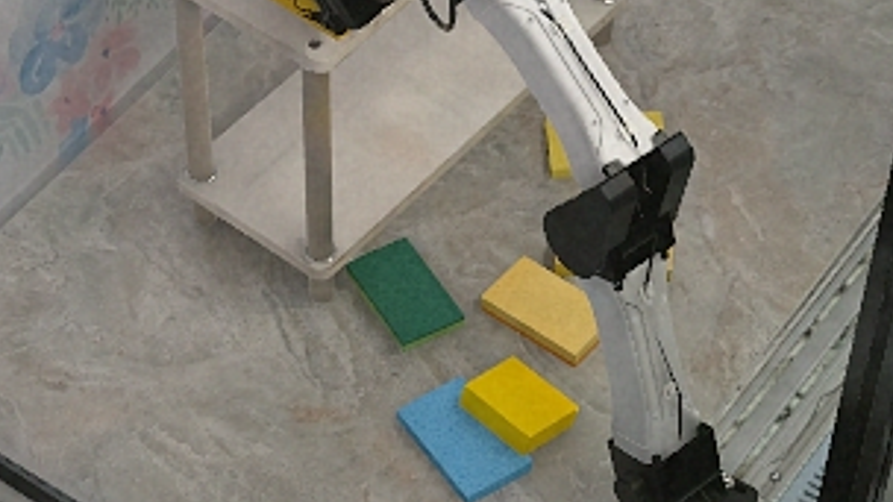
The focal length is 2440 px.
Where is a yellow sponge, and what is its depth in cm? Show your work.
Pixel: (524, 391)
Edges: (481, 376), (555, 435)
Apparent size = √((555 − 481)² + (435 − 376)²) = 95 px
True size ≈ 8.8 cm
Distance from the camera = focal length × true size / apparent size = 2440 × 8.8 / 95 = 226.0 cm
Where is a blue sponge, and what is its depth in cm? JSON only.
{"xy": [450, 444], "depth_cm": 226.1}
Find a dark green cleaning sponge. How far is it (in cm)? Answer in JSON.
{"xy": [424, 300], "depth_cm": 237.0}
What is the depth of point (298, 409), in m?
2.314
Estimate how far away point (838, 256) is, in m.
2.446
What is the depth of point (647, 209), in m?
1.949
